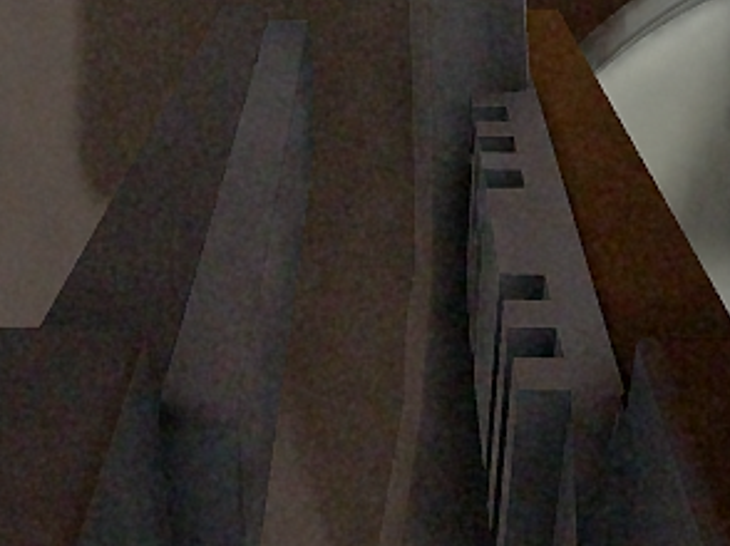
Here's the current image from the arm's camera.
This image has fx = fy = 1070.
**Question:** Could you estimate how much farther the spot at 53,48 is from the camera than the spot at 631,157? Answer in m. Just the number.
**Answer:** 0.080

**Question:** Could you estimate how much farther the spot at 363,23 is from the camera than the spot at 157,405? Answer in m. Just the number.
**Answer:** 0.042

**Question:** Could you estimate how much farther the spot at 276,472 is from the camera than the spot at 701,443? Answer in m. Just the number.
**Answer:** 0.069

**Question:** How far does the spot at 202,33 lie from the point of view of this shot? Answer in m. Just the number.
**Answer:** 0.116

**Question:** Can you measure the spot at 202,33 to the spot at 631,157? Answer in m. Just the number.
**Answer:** 0.070

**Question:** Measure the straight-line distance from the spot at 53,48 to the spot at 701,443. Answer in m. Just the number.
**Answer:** 0.121

